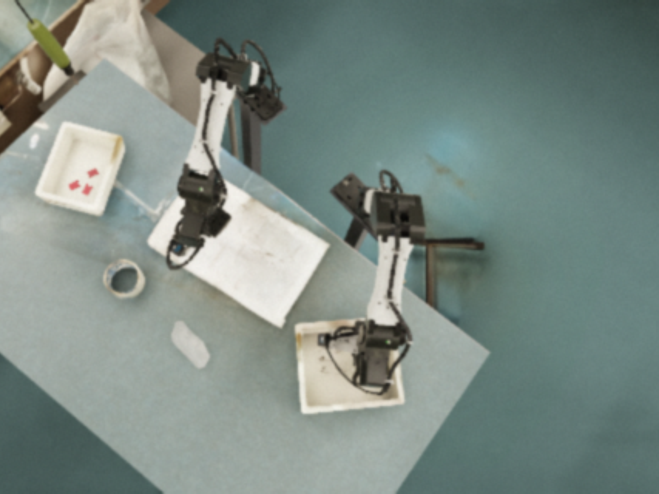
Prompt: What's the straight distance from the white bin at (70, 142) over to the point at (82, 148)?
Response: Approximately 0.03m.

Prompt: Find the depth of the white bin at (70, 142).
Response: Around 1.54m.

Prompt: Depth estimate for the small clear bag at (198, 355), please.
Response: Close to 1.41m.

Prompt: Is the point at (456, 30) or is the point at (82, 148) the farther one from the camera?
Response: The point at (456, 30) is further away.

